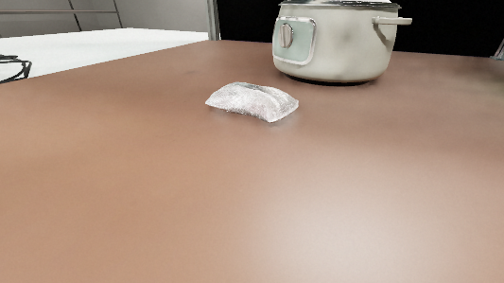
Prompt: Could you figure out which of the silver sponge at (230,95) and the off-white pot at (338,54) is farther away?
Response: It's the off-white pot.

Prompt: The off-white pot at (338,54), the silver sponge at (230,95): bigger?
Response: In real life, the off-white pot.

